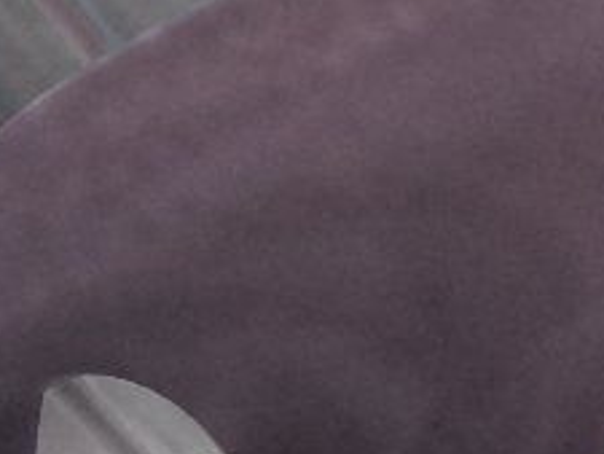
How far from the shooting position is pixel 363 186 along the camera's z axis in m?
0.061

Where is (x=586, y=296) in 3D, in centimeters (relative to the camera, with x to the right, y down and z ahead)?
(1.6, 0.4, 6.3)

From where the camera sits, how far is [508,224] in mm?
61

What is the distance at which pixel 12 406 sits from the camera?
73 millimetres

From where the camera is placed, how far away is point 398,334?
0.215ft

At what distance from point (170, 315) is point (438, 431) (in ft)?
0.058

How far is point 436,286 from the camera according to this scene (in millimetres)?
63

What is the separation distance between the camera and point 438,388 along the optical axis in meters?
0.067

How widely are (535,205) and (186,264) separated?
0.065 ft

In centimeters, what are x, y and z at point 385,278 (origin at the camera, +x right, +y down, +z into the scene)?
(0.5, 0.3, 6.3)

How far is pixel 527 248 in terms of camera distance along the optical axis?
6.2 cm

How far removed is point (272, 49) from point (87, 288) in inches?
0.69

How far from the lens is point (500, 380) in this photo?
67 millimetres
